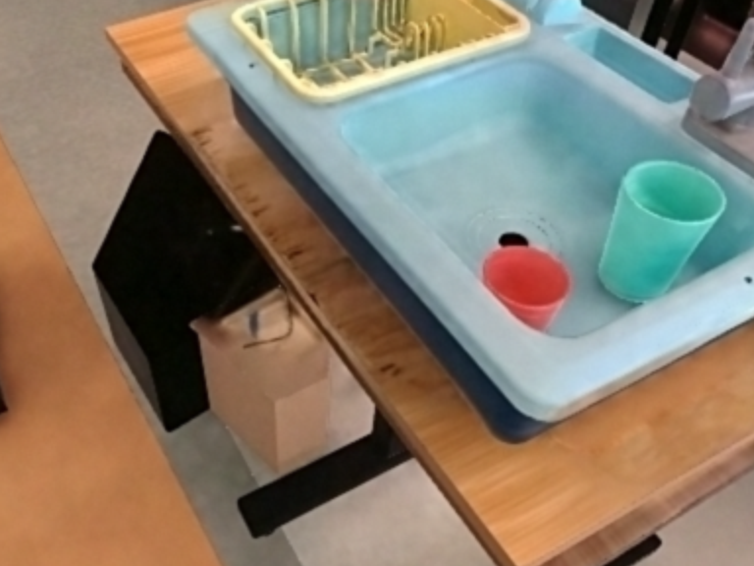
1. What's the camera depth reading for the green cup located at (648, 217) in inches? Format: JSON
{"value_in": 15.1}
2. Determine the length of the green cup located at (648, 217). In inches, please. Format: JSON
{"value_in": 3.1}
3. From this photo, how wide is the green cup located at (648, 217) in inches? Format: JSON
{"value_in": 1.8}
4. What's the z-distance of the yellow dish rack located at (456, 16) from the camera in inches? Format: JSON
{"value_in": 22.2}
